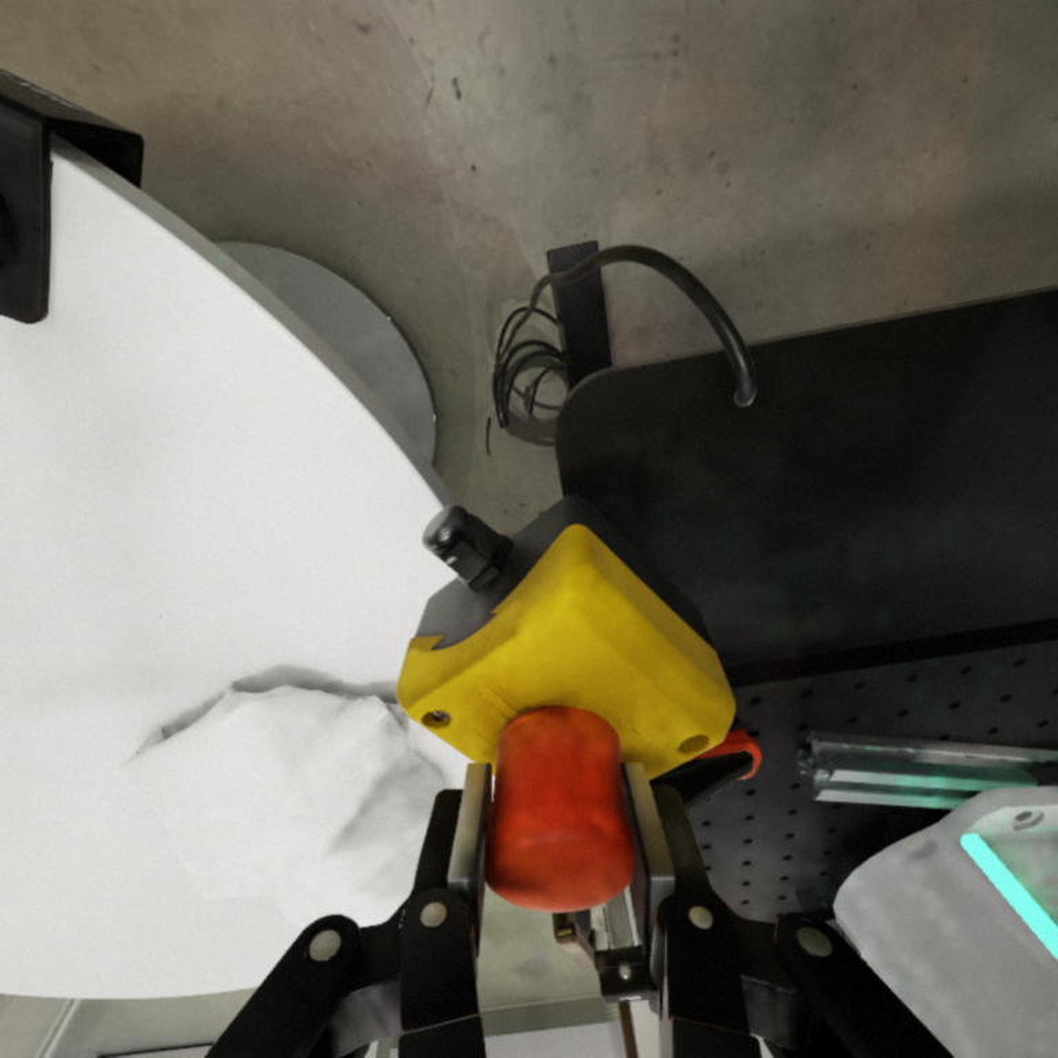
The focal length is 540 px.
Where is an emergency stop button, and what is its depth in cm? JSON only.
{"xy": [575, 621], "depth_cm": 13.5}
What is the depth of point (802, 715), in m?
0.276
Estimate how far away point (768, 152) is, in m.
0.811
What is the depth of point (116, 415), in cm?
27.6
